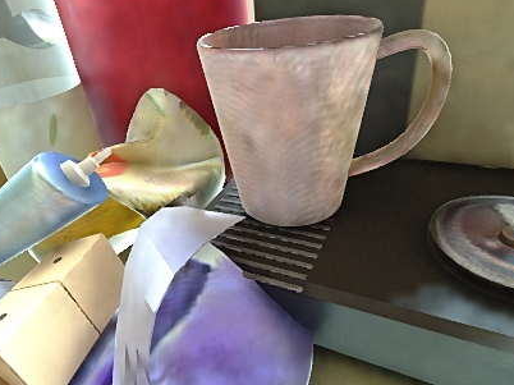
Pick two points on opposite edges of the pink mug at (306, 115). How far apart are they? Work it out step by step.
True span ≈ 12.2 cm
Edges: (222, 139), (451, 74)
Span in pixels = √((451 − 222)² + (139 − 74)²) = 238 px
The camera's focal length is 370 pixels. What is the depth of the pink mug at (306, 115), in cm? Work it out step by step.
Distance = focal length × true span ÷ span in pixels = 370 × 12.2 ÷ 238 = 19.0 cm
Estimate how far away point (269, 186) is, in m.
0.218
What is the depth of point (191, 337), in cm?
16.3
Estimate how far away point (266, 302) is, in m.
0.206
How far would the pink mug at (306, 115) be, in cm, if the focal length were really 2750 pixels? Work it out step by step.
Distance = focal length × true span ÷ span in pixels = 2750 × 12.2 ÷ 238 = 141.0 cm
